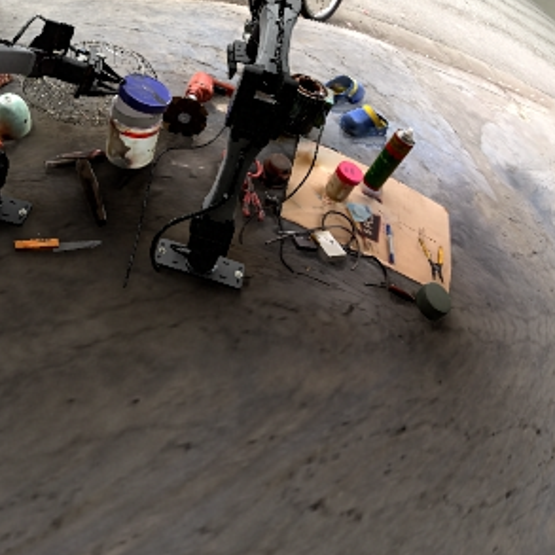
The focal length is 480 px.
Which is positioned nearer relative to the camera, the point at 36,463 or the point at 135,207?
the point at 36,463

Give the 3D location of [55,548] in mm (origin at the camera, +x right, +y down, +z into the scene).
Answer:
(-347, 440, 627)

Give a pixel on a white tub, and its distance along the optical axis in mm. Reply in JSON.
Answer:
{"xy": [141, 135], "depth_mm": 1060}

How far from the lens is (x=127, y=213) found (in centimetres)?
106.2

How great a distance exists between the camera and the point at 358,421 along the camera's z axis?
993 millimetres

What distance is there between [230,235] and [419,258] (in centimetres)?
65.6

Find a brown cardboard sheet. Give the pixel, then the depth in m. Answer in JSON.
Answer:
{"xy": [404, 213], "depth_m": 1.461}

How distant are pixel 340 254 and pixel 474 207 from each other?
77.5 cm

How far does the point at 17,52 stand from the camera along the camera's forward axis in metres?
0.734

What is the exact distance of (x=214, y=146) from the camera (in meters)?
1.305

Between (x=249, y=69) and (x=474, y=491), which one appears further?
(x=474, y=491)

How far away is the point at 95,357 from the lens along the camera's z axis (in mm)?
843

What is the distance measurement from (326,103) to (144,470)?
3.642 feet

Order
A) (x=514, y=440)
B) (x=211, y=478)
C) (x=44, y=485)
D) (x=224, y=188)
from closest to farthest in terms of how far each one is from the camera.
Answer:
(x=44, y=485), (x=211, y=478), (x=224, y=188), (x=514, y=440)

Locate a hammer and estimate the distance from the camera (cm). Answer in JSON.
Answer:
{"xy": [89, 196], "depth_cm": 102.6}

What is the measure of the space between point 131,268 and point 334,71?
133.8 centimetres

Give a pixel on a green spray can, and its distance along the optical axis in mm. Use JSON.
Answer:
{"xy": [394, 150], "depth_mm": 1334}

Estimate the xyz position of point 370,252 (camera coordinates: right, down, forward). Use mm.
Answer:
(252, -70, 1291)

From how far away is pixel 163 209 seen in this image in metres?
1.107

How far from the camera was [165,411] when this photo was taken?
839mm

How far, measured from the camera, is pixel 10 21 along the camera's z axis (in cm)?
138.9
